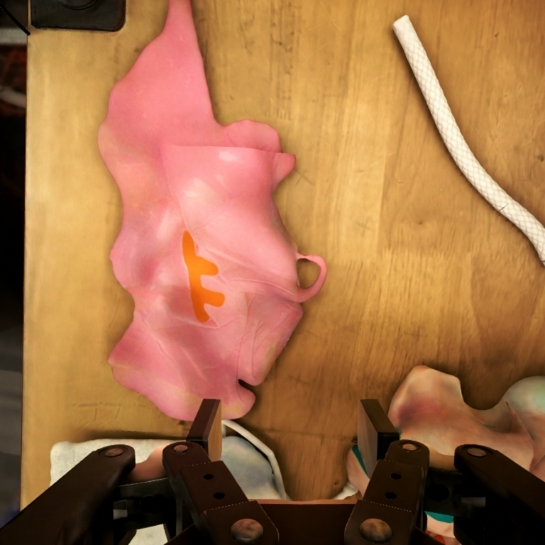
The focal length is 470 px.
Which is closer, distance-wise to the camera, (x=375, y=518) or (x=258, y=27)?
(x=375, y=518)

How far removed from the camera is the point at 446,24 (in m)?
0.364

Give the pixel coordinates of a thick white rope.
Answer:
[480, 174]

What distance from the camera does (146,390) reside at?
0.377 metres

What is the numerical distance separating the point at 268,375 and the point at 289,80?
0.244 meters

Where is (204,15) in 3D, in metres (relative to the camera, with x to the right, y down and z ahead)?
(-0.055, -0.205, 0.375)

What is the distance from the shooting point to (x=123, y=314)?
40.6 cm

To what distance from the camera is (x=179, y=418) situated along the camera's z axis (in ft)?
1.268

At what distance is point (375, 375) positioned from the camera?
0.397 meters

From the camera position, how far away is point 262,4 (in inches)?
14.61

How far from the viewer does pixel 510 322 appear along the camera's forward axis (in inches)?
15.17

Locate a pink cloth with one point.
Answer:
(167, 150)

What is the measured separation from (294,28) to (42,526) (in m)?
0.372

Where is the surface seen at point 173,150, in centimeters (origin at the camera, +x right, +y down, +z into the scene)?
(-7.2, -8.8, 34.1)

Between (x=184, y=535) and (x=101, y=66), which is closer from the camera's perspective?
(x=184, y=535)

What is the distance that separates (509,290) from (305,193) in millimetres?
184

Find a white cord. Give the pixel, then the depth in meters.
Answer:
(223, 428), 0.408 meters

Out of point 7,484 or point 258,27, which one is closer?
point 258,27

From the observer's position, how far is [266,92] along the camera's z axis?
378mm

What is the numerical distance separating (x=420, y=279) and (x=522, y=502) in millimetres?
286
